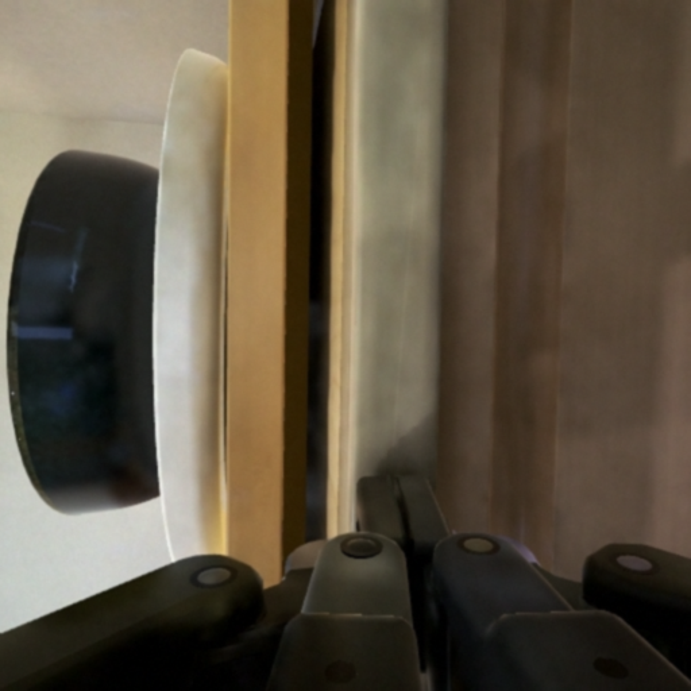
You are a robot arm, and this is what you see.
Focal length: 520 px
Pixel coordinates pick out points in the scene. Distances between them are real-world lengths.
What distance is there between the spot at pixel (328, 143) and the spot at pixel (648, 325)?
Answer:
The segment joining the spot at pixel (328, 143) and the spot at pixel (648, 325) has a length of 12.4 centimeters.
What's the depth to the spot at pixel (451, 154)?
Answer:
The spot at pixel (451, 154) has a depth from the camera of 15.4 centimeters.
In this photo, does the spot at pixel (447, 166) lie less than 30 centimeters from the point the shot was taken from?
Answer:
Yes.
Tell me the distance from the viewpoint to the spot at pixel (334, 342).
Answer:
Seen from the camera, the spot at pixel (334, 342) lies at a depth of 16.8 centimeters.
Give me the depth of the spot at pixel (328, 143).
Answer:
Measured from the camera, the spot at pixel (328, 143) is 18.5 centimeters away.
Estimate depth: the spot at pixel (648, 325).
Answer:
The camera sees the spot at pixel (648, 325) at a depth of 16.8 centimeters.
